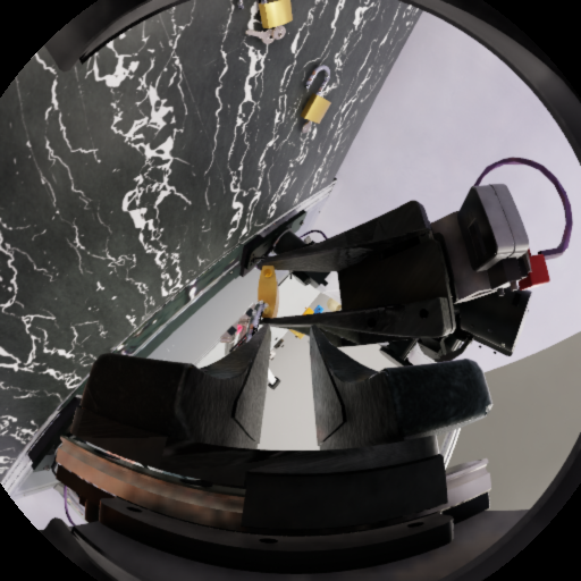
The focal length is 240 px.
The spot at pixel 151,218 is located 7.0 in from the end effector's fingertips.
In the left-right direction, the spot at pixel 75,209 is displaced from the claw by 6.4 in to the left.
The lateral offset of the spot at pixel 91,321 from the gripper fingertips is 9.1 in to the left.
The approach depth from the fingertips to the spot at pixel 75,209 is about 1.7 in.
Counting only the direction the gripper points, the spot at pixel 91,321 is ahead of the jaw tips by 1.1 in.
